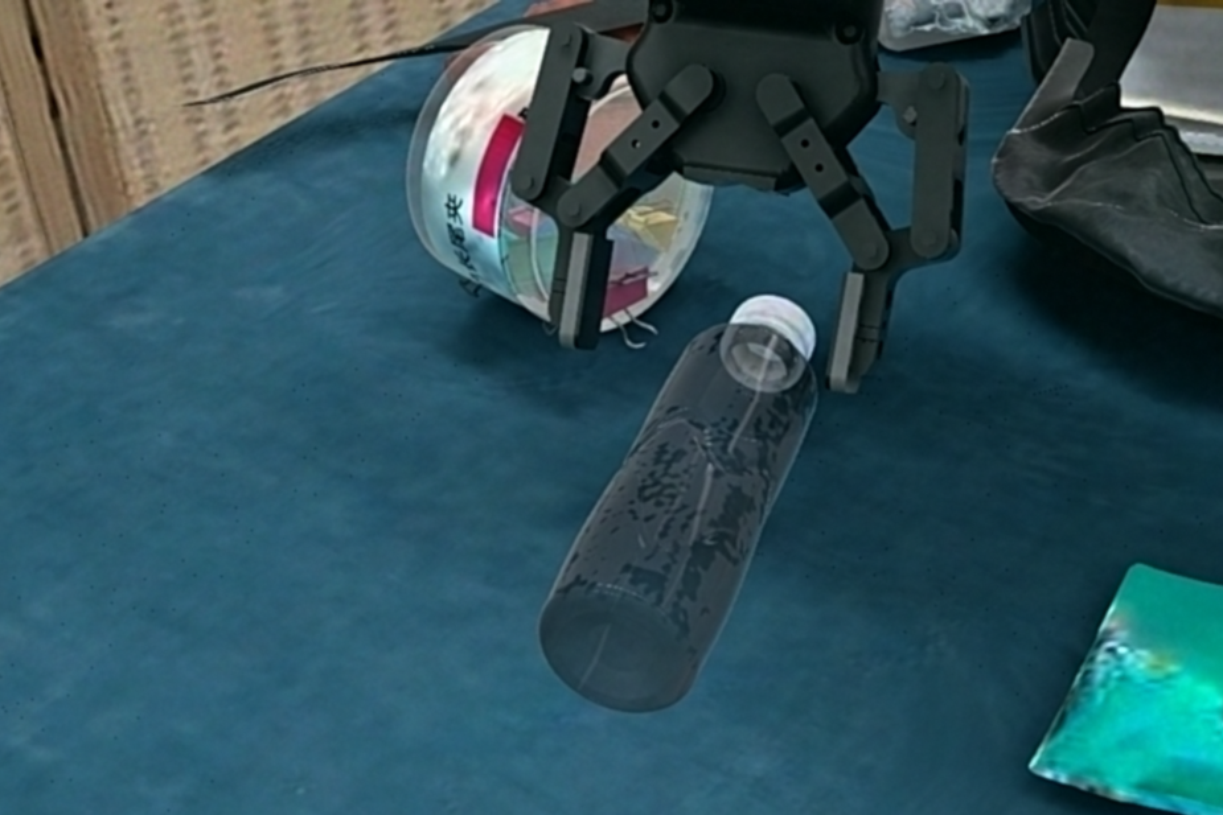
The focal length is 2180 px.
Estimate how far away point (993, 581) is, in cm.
73.1
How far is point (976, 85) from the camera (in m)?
0.97
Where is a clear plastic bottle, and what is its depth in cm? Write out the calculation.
Location: (746, 416)
Edge pixels: (612, 479), (754, 550)
Span in pixels = √((754 − 612)² + (550 − 479)²) = 159 px
Real span ≈ 5.1 cm
Distance from the camera = focal length × real span ÷ span in pixels = 2180 × 5.1 ÷ 159 = 69.9 cm
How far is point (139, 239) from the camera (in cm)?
93.3
